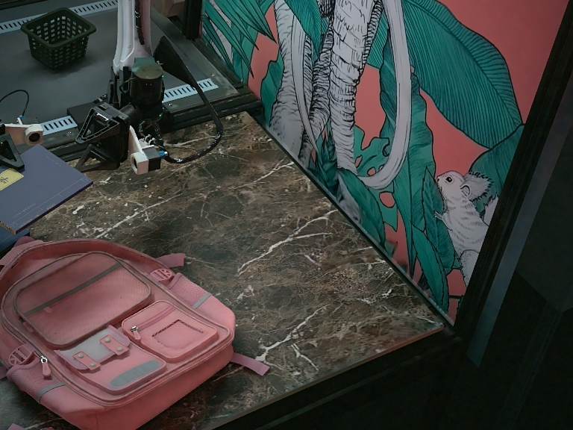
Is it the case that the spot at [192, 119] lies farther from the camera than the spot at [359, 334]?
yes
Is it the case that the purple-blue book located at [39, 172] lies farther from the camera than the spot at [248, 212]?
no
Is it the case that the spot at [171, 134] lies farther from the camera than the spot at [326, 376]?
yes
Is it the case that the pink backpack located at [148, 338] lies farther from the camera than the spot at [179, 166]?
no
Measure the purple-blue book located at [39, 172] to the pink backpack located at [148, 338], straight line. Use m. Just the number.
0.34
